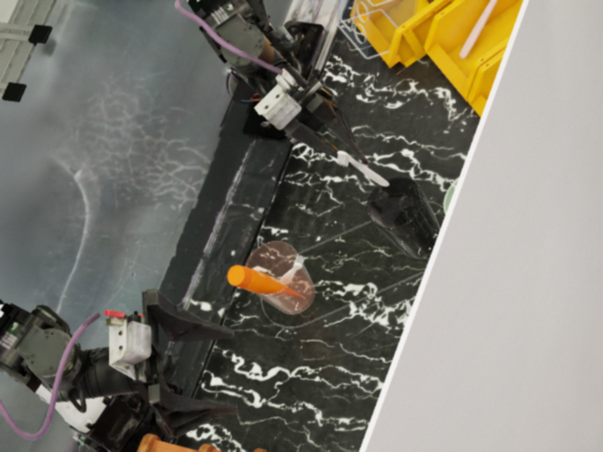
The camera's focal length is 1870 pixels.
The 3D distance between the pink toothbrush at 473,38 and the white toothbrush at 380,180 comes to 0.35 m.
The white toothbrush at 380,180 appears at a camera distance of 2.50 m.
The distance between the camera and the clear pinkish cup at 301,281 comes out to 2.59 m.
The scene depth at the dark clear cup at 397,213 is 2.60 m.
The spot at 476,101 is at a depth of 2.67 m.
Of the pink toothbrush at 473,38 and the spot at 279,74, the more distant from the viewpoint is the pink toothbrush at 473,38.
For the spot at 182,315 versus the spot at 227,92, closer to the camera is the spot at 182,315.
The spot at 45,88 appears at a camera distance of 3.04 m.
